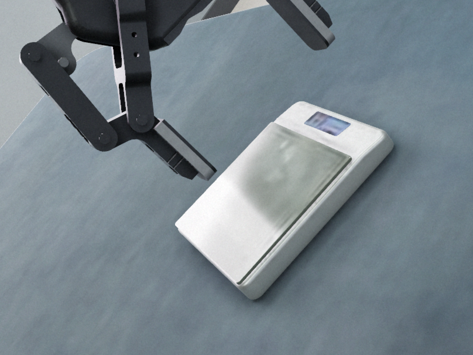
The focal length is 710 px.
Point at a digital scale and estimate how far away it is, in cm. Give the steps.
Position in the image: (237, 232)
Edges: (213, 264), (351, 118)
Size in the image = √((351 − 213)² + (264 − 118)²) = 201 px
Real size ≈ 12.6 cm
Depth = focal length × real size / size in the image = 710 × 12.6 / 201 = 44.5 cm
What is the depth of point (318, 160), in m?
0.44
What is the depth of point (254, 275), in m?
0.41
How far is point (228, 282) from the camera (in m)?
0.44
